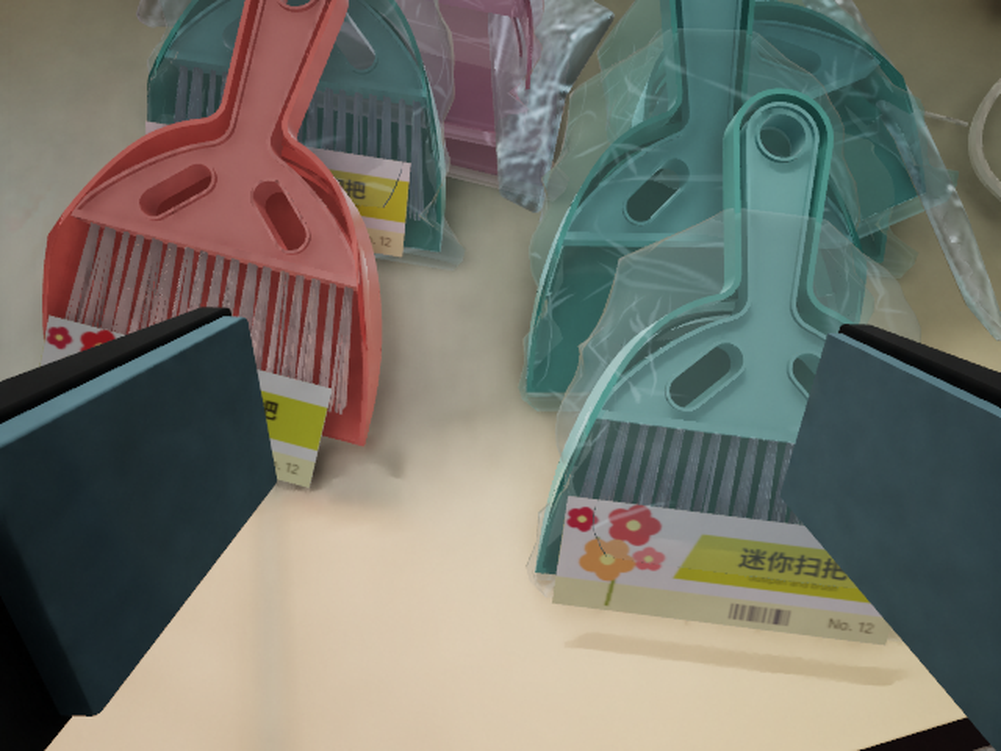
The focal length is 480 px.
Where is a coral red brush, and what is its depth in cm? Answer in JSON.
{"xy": [329, 252], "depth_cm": 18.1}
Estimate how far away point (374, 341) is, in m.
0.189
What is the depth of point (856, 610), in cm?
16.8
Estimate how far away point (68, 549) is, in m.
0.041
